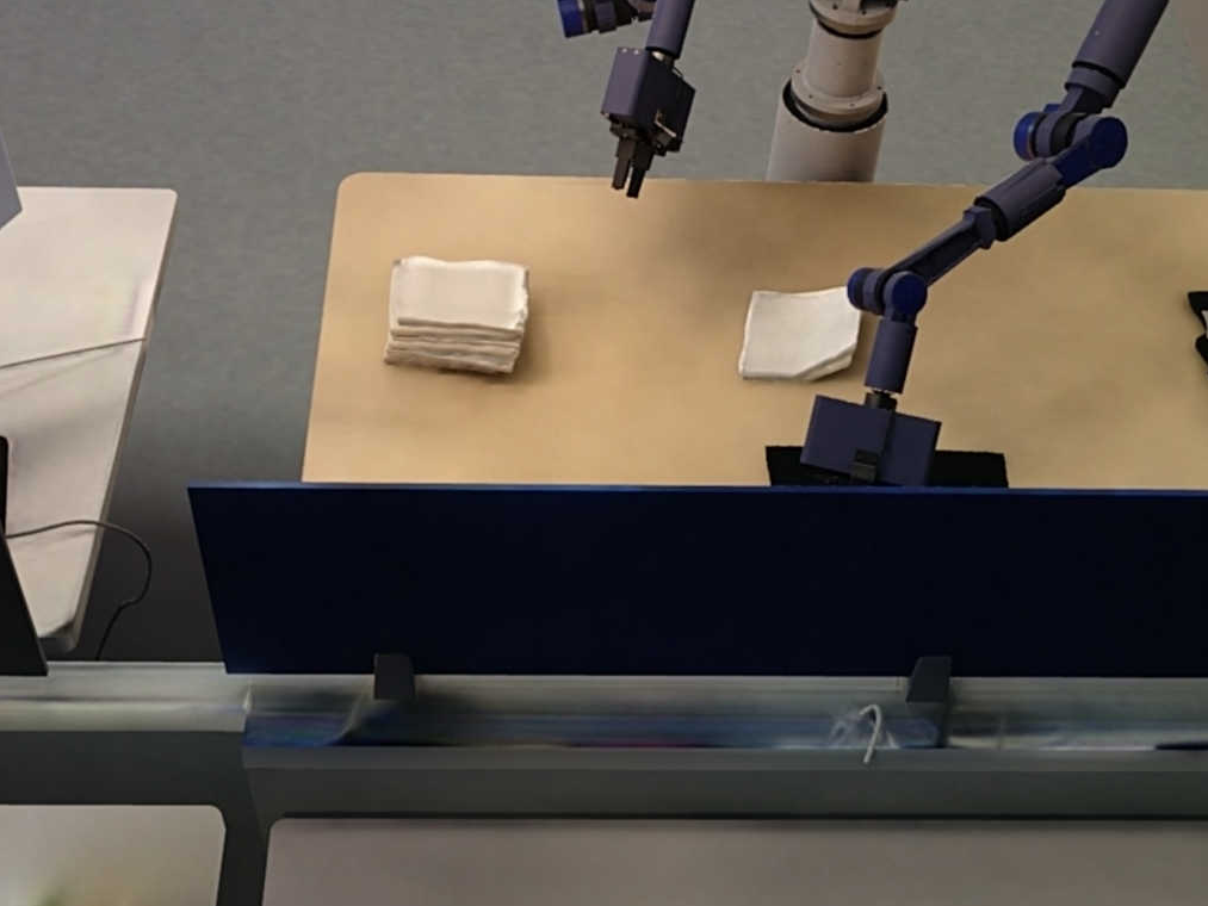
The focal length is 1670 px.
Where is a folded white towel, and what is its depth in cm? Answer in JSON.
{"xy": [824, 341], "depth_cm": 221.5}
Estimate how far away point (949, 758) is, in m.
1.794
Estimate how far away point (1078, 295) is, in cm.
233.4
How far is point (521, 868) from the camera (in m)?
1.824
